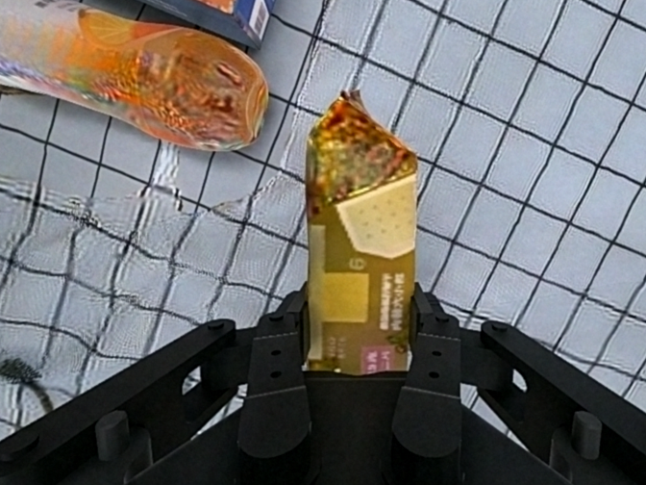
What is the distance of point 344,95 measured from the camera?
0.394ft

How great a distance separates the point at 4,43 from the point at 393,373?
0.782 feet

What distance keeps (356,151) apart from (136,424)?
10.1 centimetres

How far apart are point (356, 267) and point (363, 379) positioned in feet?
0.169

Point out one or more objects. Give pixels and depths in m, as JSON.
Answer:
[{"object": "yellow gold biscuit pack", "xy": [368, 223], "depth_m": 0.122}]

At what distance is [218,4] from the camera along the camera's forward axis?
0.165m

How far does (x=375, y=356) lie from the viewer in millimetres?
137

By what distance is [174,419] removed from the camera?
0.095 meters

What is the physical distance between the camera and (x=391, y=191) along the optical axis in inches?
4.66

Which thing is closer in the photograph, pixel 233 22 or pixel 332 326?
pixel 332 326

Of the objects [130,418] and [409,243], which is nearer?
[130,418]

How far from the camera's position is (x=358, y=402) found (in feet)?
0.243

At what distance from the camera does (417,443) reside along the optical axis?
52 mm

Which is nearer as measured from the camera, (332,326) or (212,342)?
(212,342)

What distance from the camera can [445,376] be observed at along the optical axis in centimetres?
7.0

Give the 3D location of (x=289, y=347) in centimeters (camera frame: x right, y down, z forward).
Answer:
(-0.6, 2.7, 8.8)

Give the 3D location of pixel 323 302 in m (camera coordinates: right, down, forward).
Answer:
(0.004, 0.023, 0.130)

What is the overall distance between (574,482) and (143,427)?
95 millimetres
